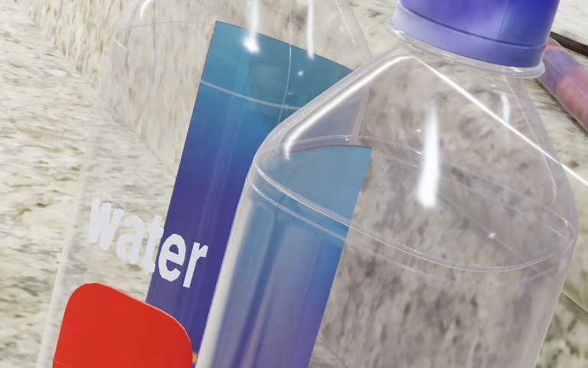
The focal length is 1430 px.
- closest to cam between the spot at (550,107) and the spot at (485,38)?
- That's the spot at (485,38).
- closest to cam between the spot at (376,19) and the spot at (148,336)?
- That's the spot at (148,336).
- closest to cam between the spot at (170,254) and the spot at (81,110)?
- That's the spot at (170,254).
